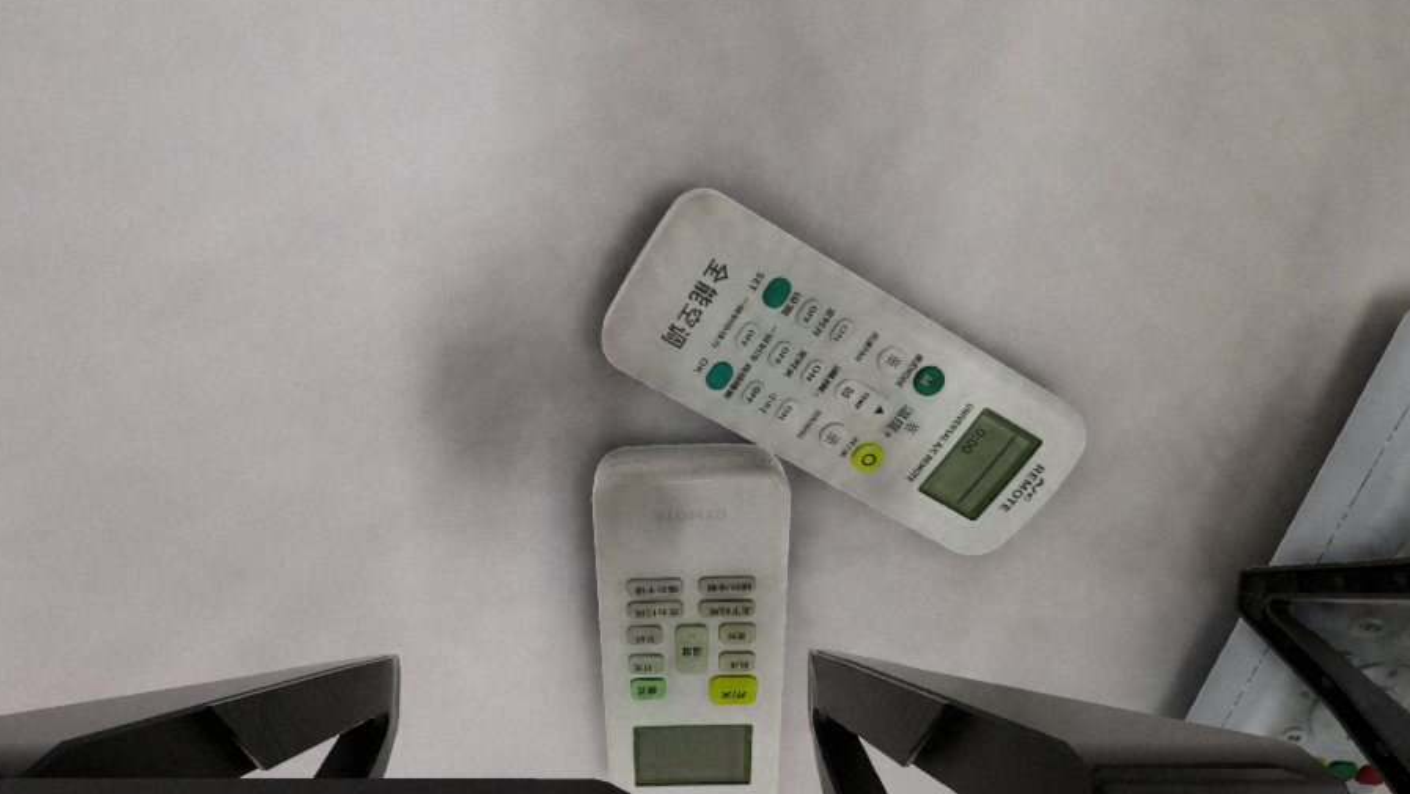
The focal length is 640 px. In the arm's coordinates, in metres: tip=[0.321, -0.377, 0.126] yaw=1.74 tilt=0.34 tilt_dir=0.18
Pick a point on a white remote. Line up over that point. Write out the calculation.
White remote: at (692, 536)
Going straight down, the gripper lands at: (617, 522)
Offset right in the picture: about 0.022 m
Offset up in the picture: about -0.005 m
Picture right, in the arm's axes = (cos(yaw), sin(yaw)) = (cos(1.74), sin(1.74)) = (-0.168, 0.986)
Picture up, in the arm's axes = (-sin(yaw), cos(yaw)) = (-0.986, -0.168)
Move = offset right * picture right + offset up * picture up = 0.022 * (-0.168, 0.986) + (-0.005) * (-0.986, -0.168) = (0.001, 0.023) m
Target = tip + move = (0.321, -0.377) + (0.001, 0.023) = (0.322, -0.354) m
Length of the move = sqrt(0.001^2 + 0.023^2) = 0.023 m
Lined up already (within 0.02 m)? 0.023 >= 0.02, so no
